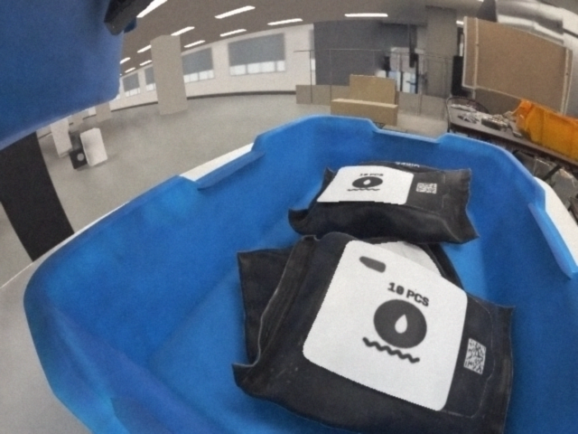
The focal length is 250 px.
Question: Checking: how far is the orange bin seen at (x=558, y=129) from my camera right now (inches)?
Answer: ~21.6 inches

Question: Taking depth into account, what's the distance between the side table seen at (x=469, y=130) and pixel (x=291, y=346) (inches)?
Answer: ~40.0 inches

Question: Need depth of the side table seen at (x=469, y=130) from the camera. (in inches)
Answer: ~29.4 inches

Question: Check if pixel (x=486, y=417) is closer to camera than pixel (x=21, y=205).
Answer: yep

